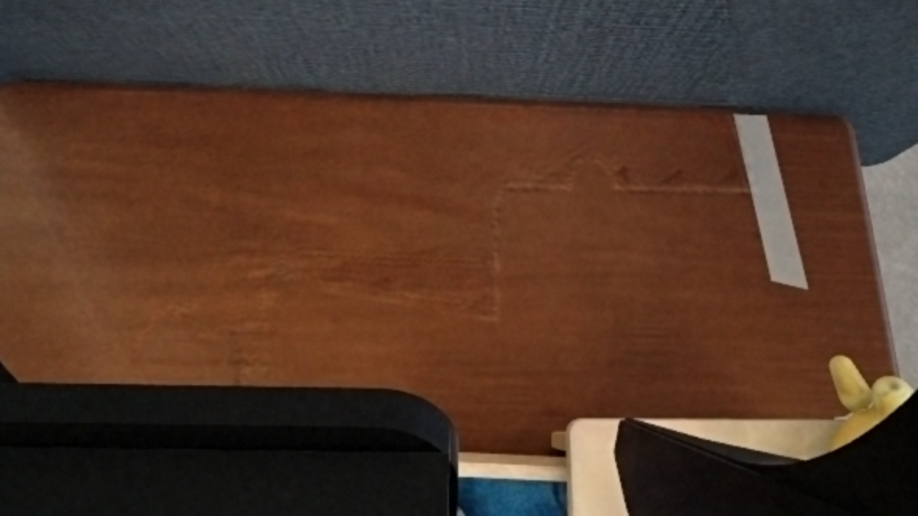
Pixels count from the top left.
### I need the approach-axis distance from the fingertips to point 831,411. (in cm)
17.3 cm.

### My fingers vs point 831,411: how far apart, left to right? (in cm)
Right 21.6 cm.

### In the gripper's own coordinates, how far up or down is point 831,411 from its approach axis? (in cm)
Down 18.3 cm.

